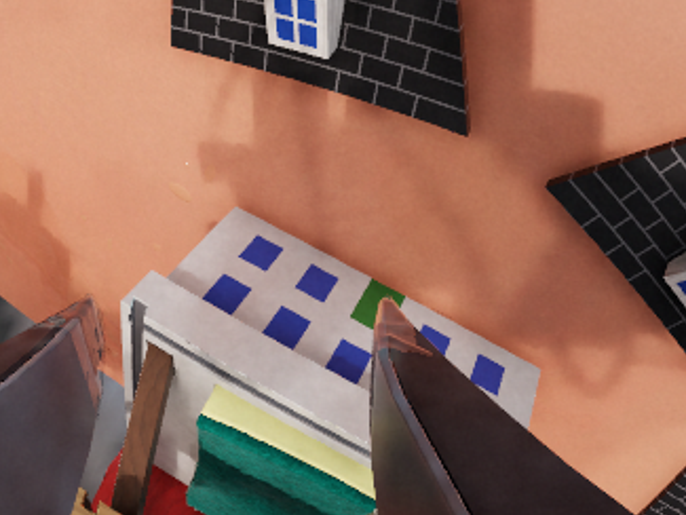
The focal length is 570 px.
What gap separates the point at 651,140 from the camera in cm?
15.9

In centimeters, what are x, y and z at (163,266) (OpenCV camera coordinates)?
(-9.6, 0.5, 29.5)

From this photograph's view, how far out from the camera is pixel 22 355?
2.36 inches

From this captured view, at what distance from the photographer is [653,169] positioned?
160mm

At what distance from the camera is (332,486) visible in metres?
0.181

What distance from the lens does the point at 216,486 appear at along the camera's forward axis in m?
0.222

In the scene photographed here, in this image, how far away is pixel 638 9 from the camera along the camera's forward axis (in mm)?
138

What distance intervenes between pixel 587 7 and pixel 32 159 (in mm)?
287

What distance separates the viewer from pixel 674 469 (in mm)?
235

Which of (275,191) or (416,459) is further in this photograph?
(275,191)

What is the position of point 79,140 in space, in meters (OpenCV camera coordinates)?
(-0.133, -0.060, 0.263)

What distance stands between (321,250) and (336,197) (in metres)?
0.029

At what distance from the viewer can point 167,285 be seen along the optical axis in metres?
0.198

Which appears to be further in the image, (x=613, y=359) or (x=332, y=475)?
(x=613, y=359)

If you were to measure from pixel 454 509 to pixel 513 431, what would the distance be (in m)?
0.012

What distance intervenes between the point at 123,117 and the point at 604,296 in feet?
0.717
